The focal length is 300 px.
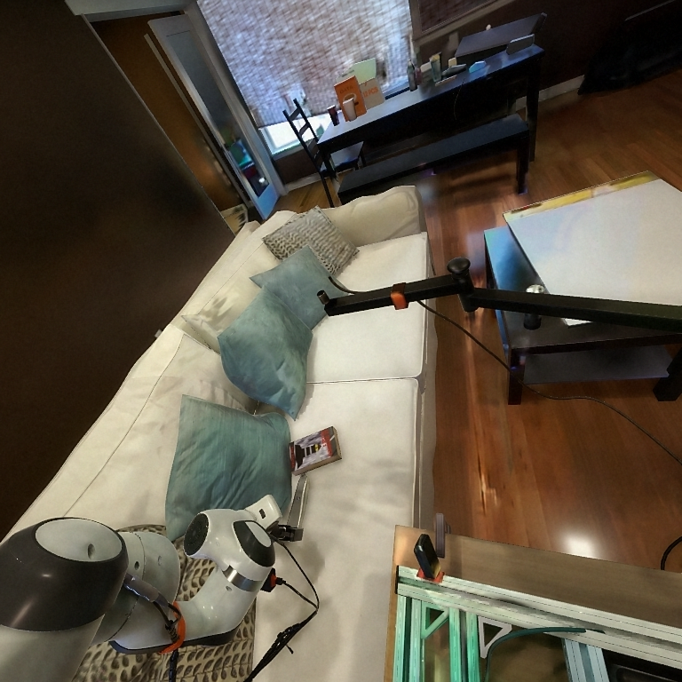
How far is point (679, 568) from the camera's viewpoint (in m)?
0.872

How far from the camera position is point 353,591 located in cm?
71.0

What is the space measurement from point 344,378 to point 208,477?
567mm

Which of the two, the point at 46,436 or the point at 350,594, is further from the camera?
the point at 46,436

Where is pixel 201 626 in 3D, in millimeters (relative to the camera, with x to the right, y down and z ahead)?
(-233, 476, 495)

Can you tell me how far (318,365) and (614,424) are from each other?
1187mm

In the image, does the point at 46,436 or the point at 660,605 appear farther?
the point at 46,436

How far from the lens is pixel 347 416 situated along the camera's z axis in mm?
1037

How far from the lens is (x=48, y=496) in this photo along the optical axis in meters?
0.782

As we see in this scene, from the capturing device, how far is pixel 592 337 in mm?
981

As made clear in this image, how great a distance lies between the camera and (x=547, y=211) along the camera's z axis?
4.728 ft

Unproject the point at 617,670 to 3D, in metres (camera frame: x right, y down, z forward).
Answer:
(0.318, 0.379, 0.342)

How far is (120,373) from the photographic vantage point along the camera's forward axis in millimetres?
2089

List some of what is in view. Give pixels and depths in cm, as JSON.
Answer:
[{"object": "teal pillow", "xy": [265, 341], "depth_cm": 108.8}, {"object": "book", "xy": [320, 455], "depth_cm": 94.5}]

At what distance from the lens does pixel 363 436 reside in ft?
3.153

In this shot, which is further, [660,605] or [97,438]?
[97,438]

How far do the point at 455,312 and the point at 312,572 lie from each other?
1.514 meters

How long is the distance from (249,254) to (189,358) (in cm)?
65.1
